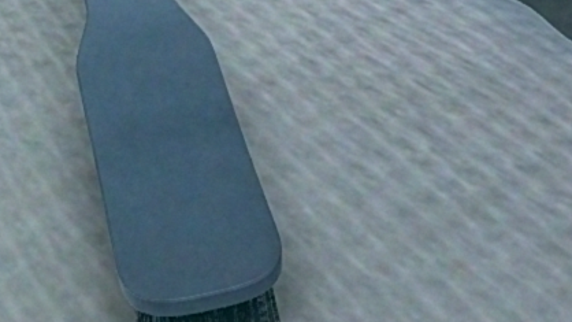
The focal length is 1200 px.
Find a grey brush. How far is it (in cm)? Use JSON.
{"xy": [186, 259], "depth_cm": 26.7}
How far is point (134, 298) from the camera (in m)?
0.260
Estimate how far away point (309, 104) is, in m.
0.357
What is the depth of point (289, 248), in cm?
30.9
